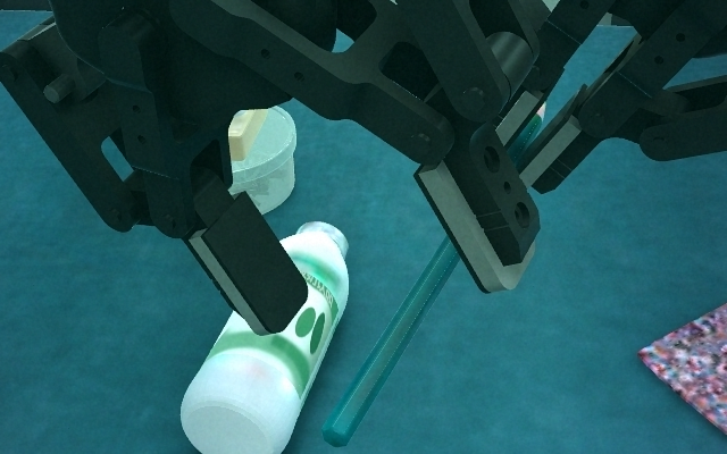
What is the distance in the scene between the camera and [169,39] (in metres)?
0.253

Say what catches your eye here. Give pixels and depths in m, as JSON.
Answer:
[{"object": "pencil", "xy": [367, 384], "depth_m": 0.270}]

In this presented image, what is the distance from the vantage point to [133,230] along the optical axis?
19.38 inches

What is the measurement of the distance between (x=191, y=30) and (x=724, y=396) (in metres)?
0.254

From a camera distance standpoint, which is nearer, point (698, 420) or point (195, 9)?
point (195, 9)

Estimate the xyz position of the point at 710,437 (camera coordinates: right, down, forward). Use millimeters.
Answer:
(123, 75, 381)

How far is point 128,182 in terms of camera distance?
304 millimetres

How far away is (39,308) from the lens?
1.484 ft

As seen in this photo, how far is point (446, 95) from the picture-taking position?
0.762 feet

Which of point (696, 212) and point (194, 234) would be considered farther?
point (696, 212)

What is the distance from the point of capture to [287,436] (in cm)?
36.6

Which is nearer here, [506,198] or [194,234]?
[506,198]

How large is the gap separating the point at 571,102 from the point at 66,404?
0.220 m

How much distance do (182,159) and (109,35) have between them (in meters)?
0.041

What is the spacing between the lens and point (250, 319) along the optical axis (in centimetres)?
30.4

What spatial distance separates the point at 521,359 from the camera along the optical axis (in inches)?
16.38

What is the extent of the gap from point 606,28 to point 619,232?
0.638ft

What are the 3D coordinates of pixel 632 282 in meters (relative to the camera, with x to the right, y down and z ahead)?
(0.112, 0.023, 0.449)
